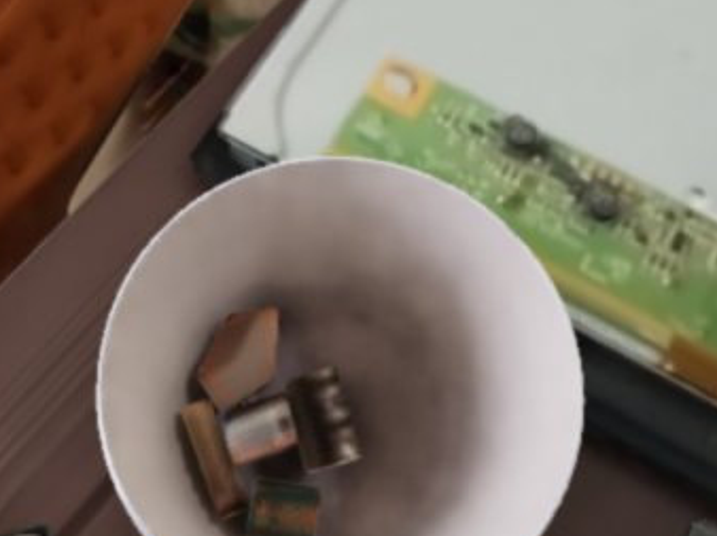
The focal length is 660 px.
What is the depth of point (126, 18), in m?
0.256
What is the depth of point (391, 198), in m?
0.125
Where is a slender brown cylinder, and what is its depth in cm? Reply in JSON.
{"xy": [223, 484], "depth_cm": 14.0}
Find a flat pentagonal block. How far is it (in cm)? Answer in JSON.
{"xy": [247, 333], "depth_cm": 15.2}
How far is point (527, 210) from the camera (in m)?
0.158
